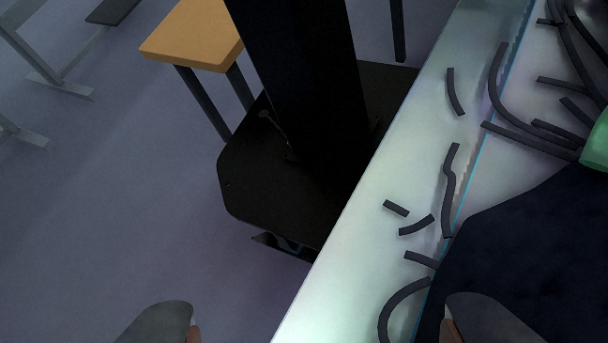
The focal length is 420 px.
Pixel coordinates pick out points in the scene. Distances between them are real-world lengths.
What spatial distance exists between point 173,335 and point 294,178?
80.9cm

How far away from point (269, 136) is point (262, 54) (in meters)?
0.345

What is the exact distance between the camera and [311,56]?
2.206 feet

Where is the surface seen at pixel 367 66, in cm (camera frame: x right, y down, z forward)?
(16.2, -27.1, 109.2)

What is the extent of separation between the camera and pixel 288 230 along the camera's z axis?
0.884 m

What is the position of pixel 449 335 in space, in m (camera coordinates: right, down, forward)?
(0.052, 0.058, 0.151)

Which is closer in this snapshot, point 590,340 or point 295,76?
point 590,340

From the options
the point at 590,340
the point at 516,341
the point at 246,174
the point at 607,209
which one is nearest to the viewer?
the point at 516,341

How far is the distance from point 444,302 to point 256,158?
0.791 m

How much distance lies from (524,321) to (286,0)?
502mm

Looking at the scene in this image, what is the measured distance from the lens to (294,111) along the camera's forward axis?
822mm

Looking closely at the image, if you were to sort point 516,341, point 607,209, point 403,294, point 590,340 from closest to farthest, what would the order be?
point 516,341, point 590,340, point 607,209, point 403,294

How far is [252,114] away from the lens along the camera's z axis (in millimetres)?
1103

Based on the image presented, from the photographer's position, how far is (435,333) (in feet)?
0.827

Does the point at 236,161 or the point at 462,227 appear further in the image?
the point at 236,161

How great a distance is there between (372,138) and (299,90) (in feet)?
0.890

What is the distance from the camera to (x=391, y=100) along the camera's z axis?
100.9 centimetres

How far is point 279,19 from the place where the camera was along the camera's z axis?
0.627m

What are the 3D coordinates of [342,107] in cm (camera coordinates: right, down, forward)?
(7.5, -12.4, 81.9)

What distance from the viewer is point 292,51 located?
2.212 feet

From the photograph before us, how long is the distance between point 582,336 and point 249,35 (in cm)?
61.0

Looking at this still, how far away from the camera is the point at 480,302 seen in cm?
16.6

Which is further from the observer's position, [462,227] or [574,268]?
[462,227]
